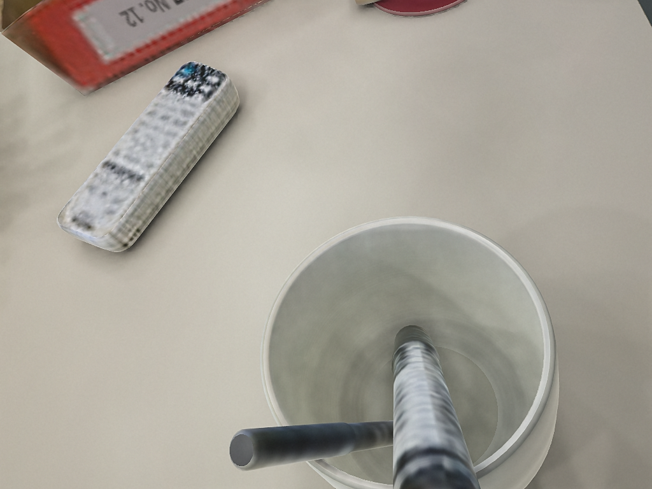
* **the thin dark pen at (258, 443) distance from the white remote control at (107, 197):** 25.5 cm.
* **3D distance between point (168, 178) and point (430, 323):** 18.7 cm.
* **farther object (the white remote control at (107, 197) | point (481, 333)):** The white remote control at (107, 197).
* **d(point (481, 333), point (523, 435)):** 10.5 cm.
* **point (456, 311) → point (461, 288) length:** 2.1 cm.
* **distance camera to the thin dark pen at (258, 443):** 10.9 cm.
